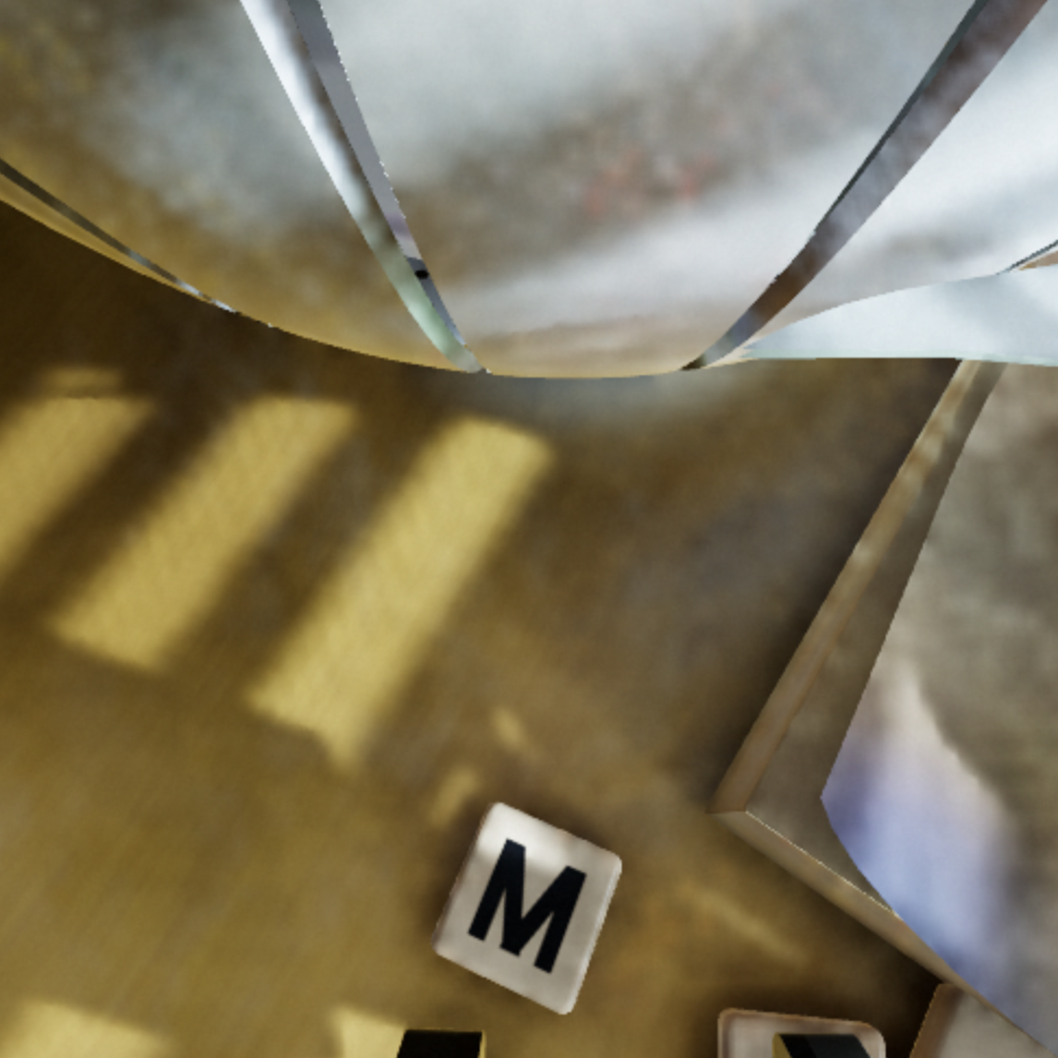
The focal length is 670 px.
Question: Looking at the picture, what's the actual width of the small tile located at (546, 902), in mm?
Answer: 19 millimeters

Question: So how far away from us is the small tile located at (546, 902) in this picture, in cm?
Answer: 8.2 centimeters

